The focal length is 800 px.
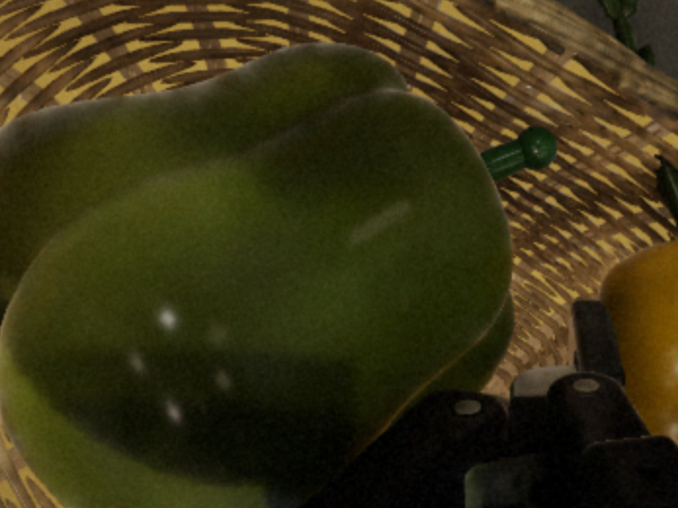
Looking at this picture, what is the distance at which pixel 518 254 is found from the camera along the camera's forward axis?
0.647 ft

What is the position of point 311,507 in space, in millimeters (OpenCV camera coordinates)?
(-2, 30, 96)

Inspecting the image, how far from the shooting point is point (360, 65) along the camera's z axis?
136mm

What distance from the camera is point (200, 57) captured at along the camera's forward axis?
0.555ft

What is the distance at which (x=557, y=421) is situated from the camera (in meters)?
0.111

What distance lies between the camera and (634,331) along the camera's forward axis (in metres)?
0.142

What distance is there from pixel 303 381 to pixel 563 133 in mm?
78

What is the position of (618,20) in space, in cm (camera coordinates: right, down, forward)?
(5.6, -4.6, 15.4)

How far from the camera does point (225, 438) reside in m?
0.108

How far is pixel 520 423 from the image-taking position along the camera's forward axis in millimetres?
119

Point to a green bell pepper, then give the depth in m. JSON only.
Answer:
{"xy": [167, 335], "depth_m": 0.107}

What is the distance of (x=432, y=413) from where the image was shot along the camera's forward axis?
0.114 metres
